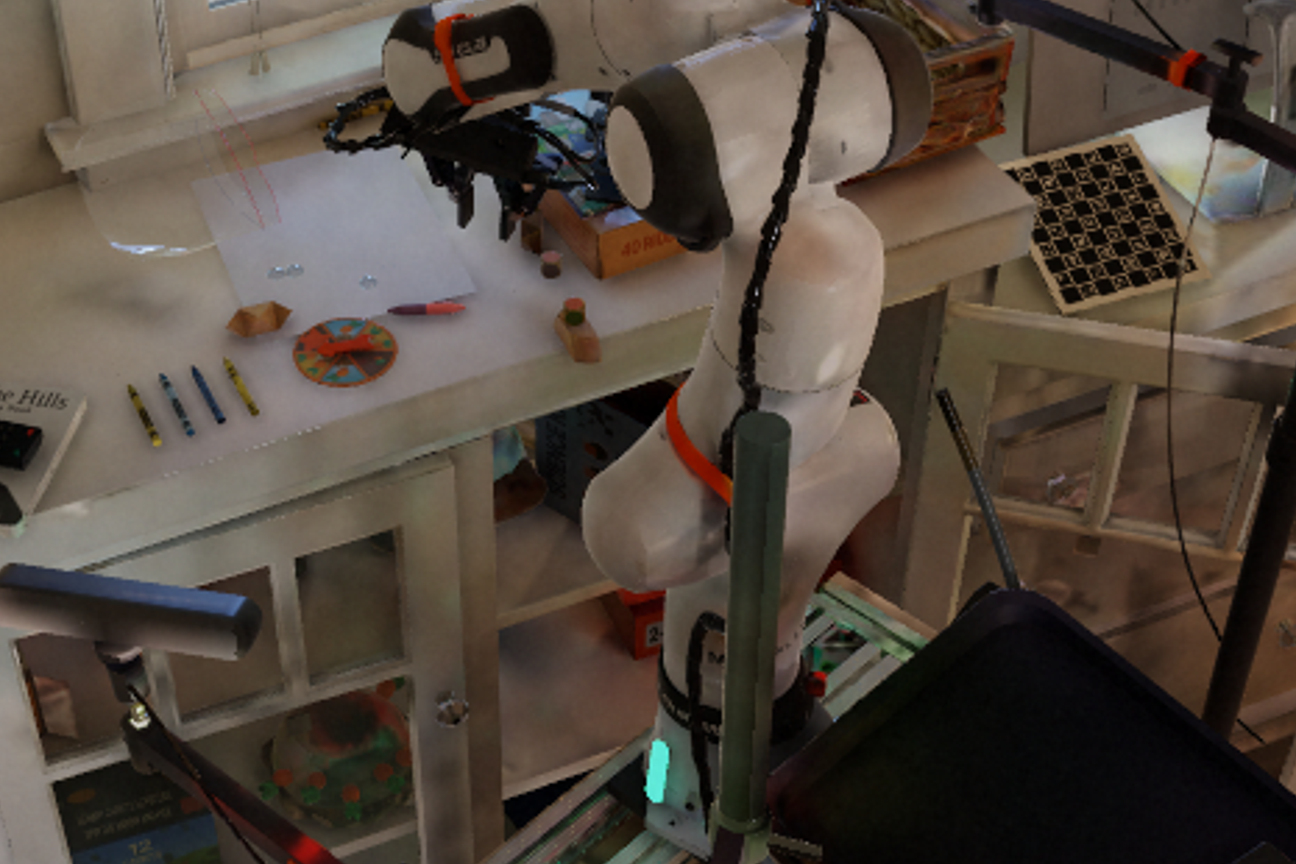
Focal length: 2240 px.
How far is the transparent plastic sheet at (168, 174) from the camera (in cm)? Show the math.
Real span ≈ 17.5 cm
Edge pixels: (86, 203), (252, 146)
Apparent span = √((252 − 86)² + (203 − 146)²) = 176 px
Depth = focal length × real span / apparent span = 2240 × 17.5 / 176 = 222.7 cm
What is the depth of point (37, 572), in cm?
139.5
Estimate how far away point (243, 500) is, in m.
2.038
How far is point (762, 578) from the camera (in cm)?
124.8
